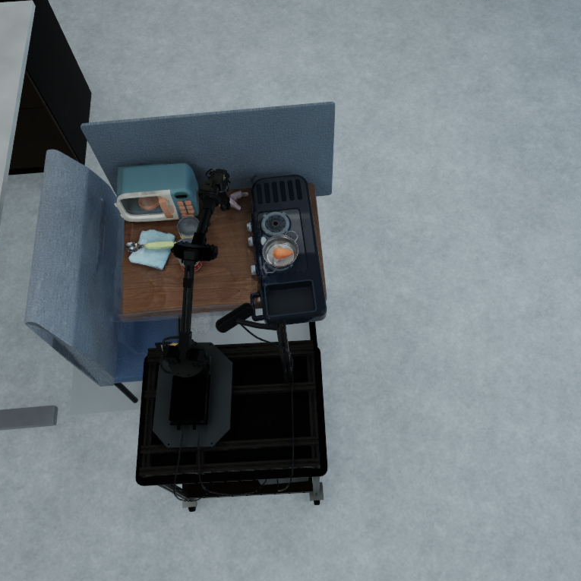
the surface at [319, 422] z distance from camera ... 1.62m
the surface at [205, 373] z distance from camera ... 1.60m
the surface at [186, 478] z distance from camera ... 1.58m
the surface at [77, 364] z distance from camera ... 1.78m
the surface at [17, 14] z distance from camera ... 2.24m
